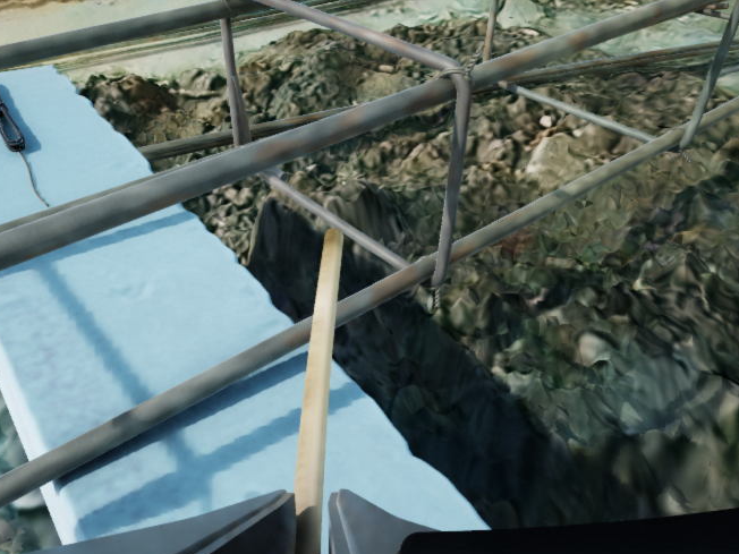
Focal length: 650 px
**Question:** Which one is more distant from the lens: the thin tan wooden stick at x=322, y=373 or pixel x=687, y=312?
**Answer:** That's pixel x=687, y=312.

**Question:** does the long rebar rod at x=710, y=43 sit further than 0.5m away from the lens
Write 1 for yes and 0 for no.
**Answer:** 1

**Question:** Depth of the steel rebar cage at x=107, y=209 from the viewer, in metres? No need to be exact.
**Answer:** Around 0.15m.

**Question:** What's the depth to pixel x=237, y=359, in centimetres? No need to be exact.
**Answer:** Maybe 21cm.

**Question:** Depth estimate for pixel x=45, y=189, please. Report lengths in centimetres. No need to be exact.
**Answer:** Its depth is about 31cm.

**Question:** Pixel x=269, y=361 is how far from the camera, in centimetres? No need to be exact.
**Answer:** 22cm.

